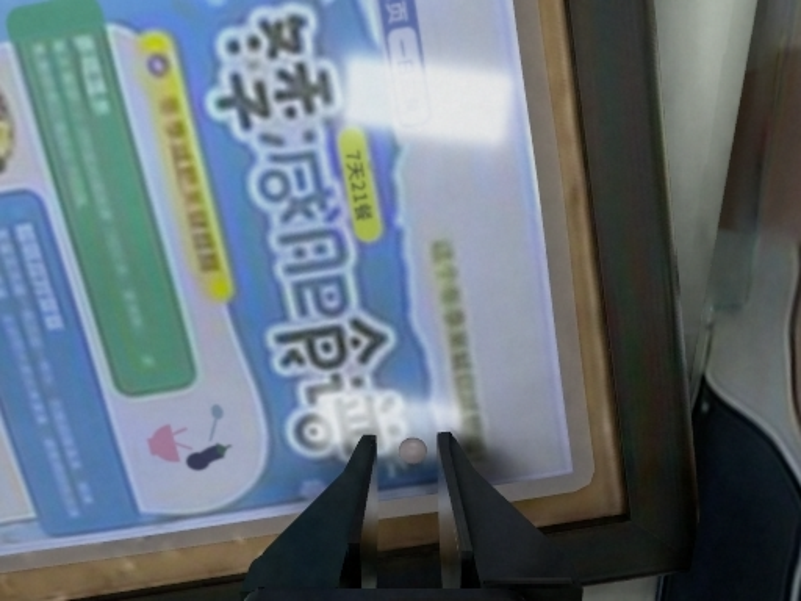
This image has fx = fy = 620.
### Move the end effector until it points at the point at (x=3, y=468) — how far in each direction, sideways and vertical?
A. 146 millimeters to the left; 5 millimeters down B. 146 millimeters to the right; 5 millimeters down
A

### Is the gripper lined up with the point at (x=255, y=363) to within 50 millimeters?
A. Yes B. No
B

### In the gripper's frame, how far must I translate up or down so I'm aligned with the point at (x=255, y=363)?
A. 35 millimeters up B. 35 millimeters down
A

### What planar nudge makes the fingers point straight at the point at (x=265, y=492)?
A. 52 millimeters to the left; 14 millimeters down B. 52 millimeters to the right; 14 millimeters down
A

